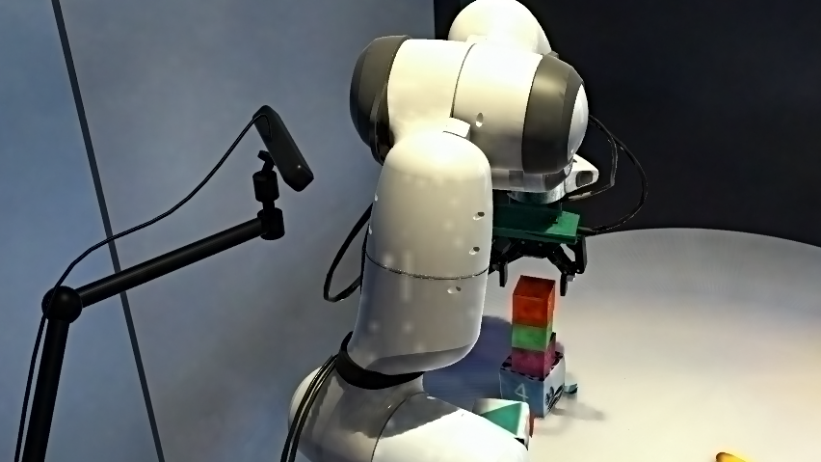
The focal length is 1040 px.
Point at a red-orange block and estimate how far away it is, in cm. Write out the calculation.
Position in the image: (542, 293)
Opposite edges: (529, 325), (537, 277)
Apparent span = √((537 − 529)² + (325 − 277)²) = 49 px
Real span ≈ 7.4 cm
Distance = focal length × real span ÷ apparent span = 1040 × 7.4 ÷ 49 = 157.1 cm
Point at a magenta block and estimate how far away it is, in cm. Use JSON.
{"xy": [522, 358], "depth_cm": 162.8}
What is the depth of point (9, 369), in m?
1.777
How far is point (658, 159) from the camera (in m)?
2.367
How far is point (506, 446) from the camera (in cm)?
91.5
